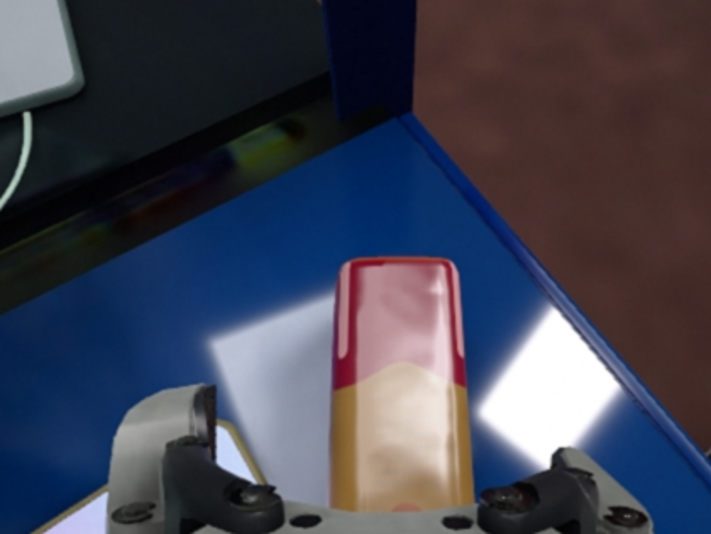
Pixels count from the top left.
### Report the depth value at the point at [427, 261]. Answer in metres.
0.233 metres.

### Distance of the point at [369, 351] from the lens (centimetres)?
21.6 centimetres.

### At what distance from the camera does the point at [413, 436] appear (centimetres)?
20.1 centimetres.

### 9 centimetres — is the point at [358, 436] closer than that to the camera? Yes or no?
No.

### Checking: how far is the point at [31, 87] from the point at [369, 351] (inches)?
11.4 inches.

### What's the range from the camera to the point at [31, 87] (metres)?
0.363 metres.

